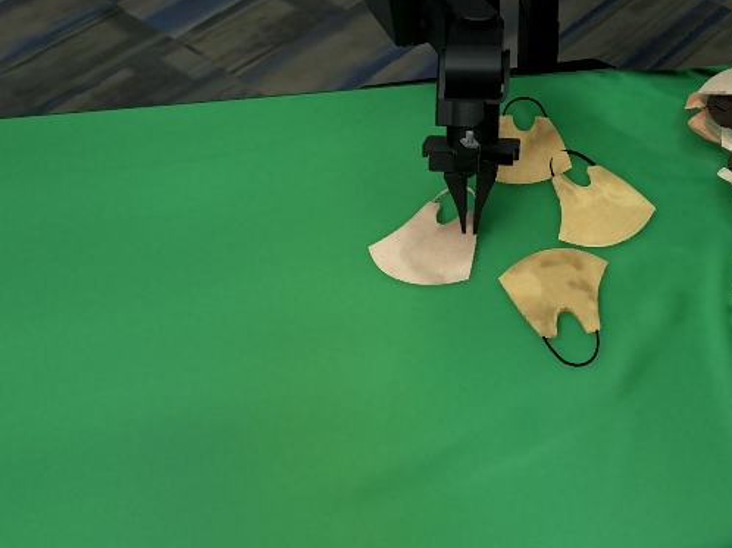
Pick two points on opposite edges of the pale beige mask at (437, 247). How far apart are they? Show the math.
Actual span ≈ 10.4 cm
Edges: (396, 278), (473, 221)
Span in the image = √((473 - 396)² + (278 - 221)²) = 96 px
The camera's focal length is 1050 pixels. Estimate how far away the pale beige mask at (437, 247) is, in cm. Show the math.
Distance from the camera = focal length × actual span / span in the image = 1050 × 10.4 / 96 = 113.8 cm
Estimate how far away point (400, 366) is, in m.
1.04
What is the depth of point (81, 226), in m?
1.18
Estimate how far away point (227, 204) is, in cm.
120.4
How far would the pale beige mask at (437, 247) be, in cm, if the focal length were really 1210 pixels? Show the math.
Distance from the camera = focal length × actual span / span in the image = 1210 × 10.4 / 96 = 131.1 cm
